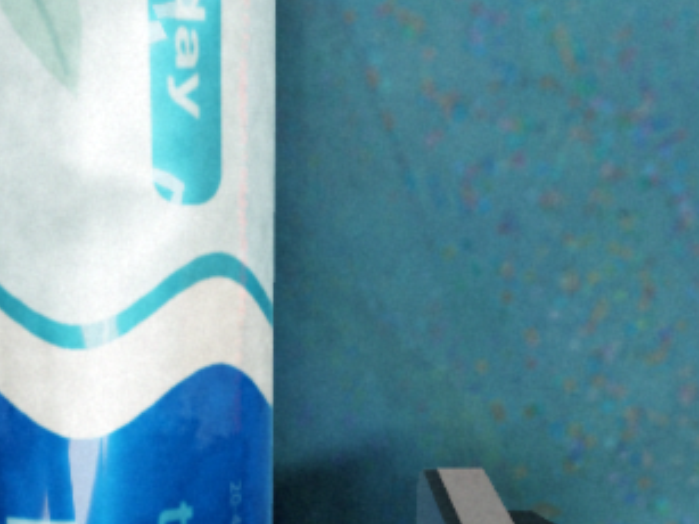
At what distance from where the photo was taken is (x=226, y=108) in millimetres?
125

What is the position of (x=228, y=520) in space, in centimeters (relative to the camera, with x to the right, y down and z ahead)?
(-1.3, 2.7, 12.6)

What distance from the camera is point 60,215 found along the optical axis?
0.392 ft

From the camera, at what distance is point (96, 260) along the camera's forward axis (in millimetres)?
120

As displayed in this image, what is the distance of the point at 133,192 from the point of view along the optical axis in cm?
12.1

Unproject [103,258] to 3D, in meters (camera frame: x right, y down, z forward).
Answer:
(-0.025, 0.000, 0.120)

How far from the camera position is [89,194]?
0.120 m

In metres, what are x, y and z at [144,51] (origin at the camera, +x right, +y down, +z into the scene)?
(-0.020, -0.021, 0.120)

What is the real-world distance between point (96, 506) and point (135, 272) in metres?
0.024

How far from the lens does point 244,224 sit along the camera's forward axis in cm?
12.7

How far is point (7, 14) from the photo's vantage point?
11.9cm

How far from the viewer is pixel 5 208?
0.395 feet

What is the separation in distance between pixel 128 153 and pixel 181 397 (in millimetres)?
25

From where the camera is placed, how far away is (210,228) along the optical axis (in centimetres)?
12.4
